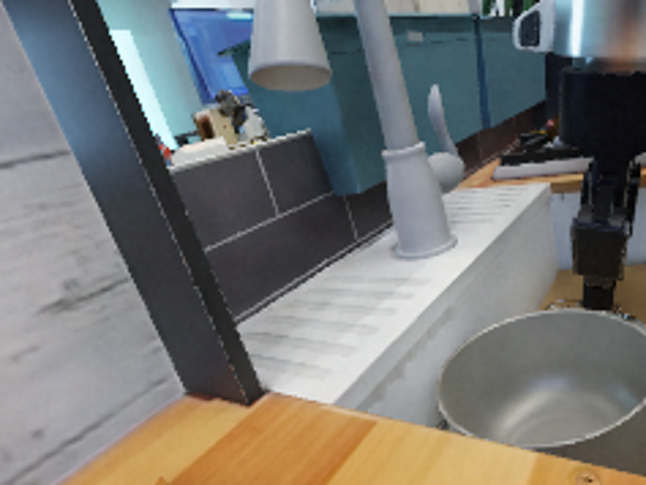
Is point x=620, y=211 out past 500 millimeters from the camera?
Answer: No.
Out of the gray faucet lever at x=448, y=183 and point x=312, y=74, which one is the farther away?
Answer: The gray faucet lever at x=448, y=183.
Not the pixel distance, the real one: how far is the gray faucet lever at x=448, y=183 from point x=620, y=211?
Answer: 125 millimeters.
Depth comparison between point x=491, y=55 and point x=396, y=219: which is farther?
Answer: Point x=491, y=55.
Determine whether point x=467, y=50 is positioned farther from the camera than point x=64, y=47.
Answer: Yes.
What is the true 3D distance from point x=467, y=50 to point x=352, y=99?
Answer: 201 millimeters.
